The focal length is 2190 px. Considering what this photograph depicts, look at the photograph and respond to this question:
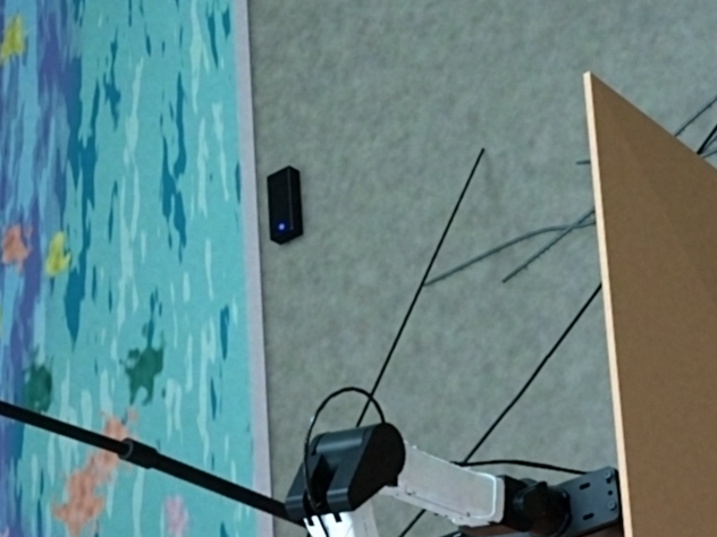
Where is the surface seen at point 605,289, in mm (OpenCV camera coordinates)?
(199, 17, 1761)

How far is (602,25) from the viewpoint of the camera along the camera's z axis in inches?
155.97

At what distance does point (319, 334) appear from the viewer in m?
4.182

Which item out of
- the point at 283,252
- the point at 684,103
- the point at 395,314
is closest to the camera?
the point at 684,103

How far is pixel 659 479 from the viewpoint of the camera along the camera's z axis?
1719 millimetres

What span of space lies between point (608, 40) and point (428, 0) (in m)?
0.484

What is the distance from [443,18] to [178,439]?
0.979 meters

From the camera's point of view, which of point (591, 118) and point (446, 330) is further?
point (446, 330)

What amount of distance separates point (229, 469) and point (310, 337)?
0.300 metres

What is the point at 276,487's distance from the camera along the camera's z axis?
412.2 centimetres

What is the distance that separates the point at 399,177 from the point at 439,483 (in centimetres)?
174.1

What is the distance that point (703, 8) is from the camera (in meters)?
3.817

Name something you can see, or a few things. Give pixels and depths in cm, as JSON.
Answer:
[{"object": "power brick", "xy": [286, 226], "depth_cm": 429.1}]

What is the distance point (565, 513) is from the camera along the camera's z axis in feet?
8.727

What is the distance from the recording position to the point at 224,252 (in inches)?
174.44

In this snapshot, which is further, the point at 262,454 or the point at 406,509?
the point at 262,454

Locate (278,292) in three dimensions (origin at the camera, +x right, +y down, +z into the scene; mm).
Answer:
(-157, 48, 4297)

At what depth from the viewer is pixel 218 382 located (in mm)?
4313
